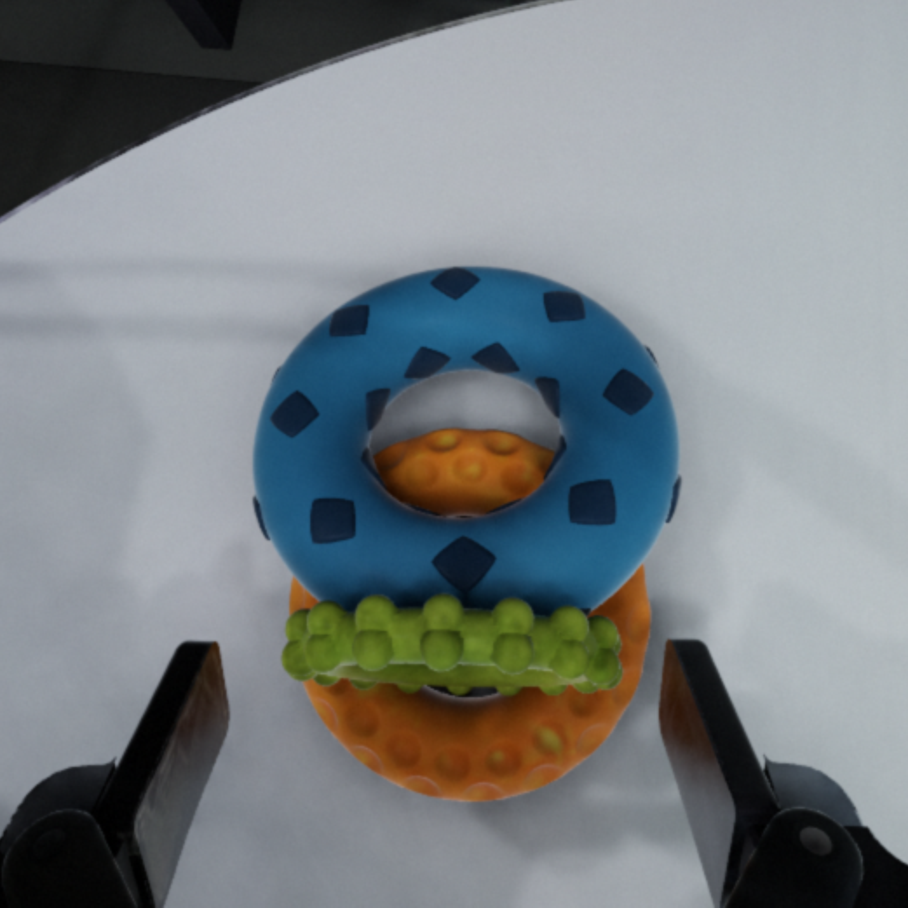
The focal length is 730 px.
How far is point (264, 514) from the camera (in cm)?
15.5
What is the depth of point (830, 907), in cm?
8.9
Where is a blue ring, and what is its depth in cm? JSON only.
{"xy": [591, 523], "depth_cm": 14.0}
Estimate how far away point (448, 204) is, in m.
0.21
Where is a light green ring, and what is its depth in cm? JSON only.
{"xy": [365, 640], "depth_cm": 12.1}
